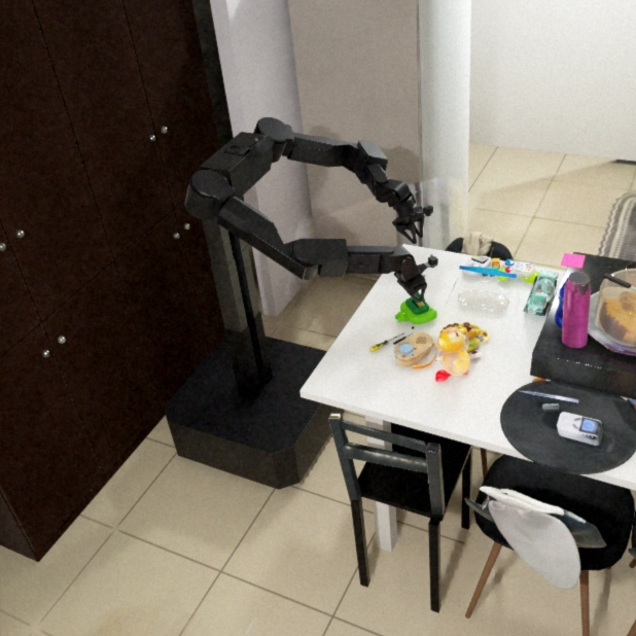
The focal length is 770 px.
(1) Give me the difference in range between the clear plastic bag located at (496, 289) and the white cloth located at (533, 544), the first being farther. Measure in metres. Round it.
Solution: 0.6 m.
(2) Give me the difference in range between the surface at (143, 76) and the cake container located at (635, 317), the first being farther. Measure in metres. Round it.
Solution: 0.7 m.
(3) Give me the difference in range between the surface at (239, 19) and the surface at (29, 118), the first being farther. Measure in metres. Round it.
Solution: 0.7 m.
